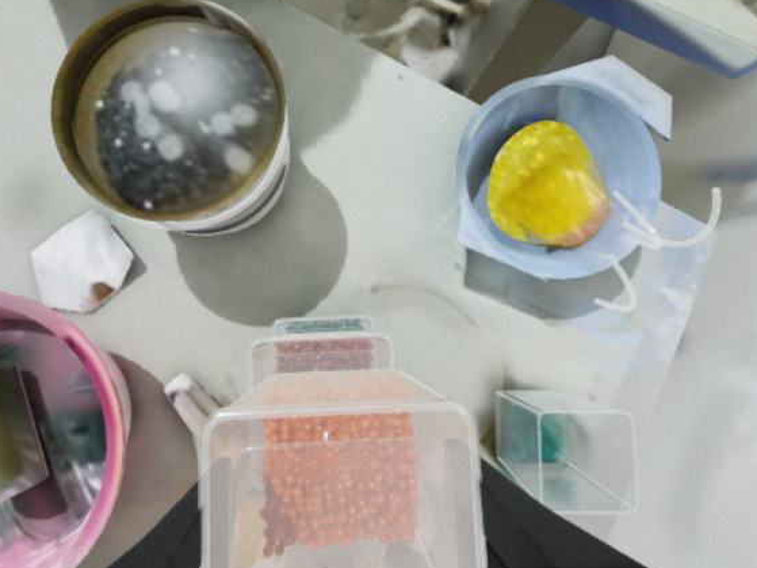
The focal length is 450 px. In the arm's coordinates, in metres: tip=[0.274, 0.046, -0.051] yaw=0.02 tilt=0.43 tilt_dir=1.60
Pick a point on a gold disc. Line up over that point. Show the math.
Gold disc: pixel (175, 113)
Where the gripper would land: (337, 448)
Error right in the picture ≈ -0.069 m
Error up in the picture ≈ 0.130 m
Picture right, in the arm's axes = (cos(yaw), sin(yaw)) = (cos(0.02), sin(0.02)) = (1.000, 0.020)
Picture up, in the arm's axes = (-sin(yaw), cos(yaw)) = (-0.020, 1.000)
Move = error right × picture right + error up × picture up = -0.069 × (1.000, 0.020) + 0.130 × (-0.020, 1.000) = (-0.072, 0.129) m
Target = tip + move = (0.274, 0.046) + (-0.072, 0.129) = (0.202, 0.175) m
Distance to move = √((-0.072)² + 0.129²) = 0.148 m
Lined up already (within 0.02 m)? 0.148 ≥ 0.02, so no
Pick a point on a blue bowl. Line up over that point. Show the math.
Blue bowl: pixel (593, 102)
Where the gripper would land: (337, 448)
Error right in the picture ≈ 0.161 m
Error up in the picture ≈ 0.149 m
Picture right, in the arm's axes = (cos(yaw), sin(yaw)) = (cos(0.02), sin(0.02)) = (1.000, 0.020)
Picture up, in the arm's axes = (-sin(yaw), cos(yaw)) = (-0.020, 1.000)
Move = error right × picture right + error up × picture up = 0.161 × (1.000, 0.020) + 0.149 × (-0.020, 1.000) = (0.158, 0.152) m
Target = tip + move = (0.274, 0.046) + (0.158, 0.152) = (0.432, 0.198) m
Distance to move = √(0.158² + 0.152²) = 0.219 m
Lined up already (within 0.02 m)? 0.219 ≥ 0.02, so no
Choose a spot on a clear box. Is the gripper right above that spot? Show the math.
Clear box: pixel (554, 448)
Where the gripper would land: (337, 448)
Error right in the picture ≈ 0.131 m
Error up in the picture ≈ -0.054 m
Picture right, in the arm's axes = (cos(yaw), sin(yaw)) = (cos(0.02), sin(0.02)) = (1.000, 0.020)
Picture up, in the arm's axes = (-sin(yaw), cos(yaw)) = (-0.020, 1.000)
Move = error right × picture right + error up × picture up = 0.131 × (1.000, 0.020) + (-0.054) × (-0.020, 1.000) = (0.132, -0.051) m
Target = tip + move = (0.274, 0.046) + (0.132, -0.051) = (0.406, -0.005) m
Distance to move = √(0.132² + (-0.051)²) = 0.142 m
Lined up (within 0.02 m)? 0.142 ≥ 0.02, so no
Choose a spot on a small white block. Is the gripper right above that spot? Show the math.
Small white block: pixel (85, 277)
Where the gripper would land: (337, 448)
Error right in the picture ≈ -0.152 m
Error up in the picture ≈ 0.061 m
Picture right, in the arm's axes = (cos(yaw), sin(yaw)) = (cos(0.02), sin(0.02)) = (1.000, 0.020)
Picture up, in the arm's axes = (-sin(yaw), cos(yaw)) = (-0.020, 1.000)
Move = error right × picture right + error up × picture up = -0.152 × (1.000, 0.020) + 0.061 × (-0.020, 1.000) = (-0.153, 0.058) m
Target = tip + move = (0.274, 0.046) + (-0.153, 0.058) = (0.121, 0.104) m
Distance to move = √((-0.153)² + 0.058²) = 0.164 m
Lined up (within 0.02 m)? 0.164 ≥ 0.02, so no
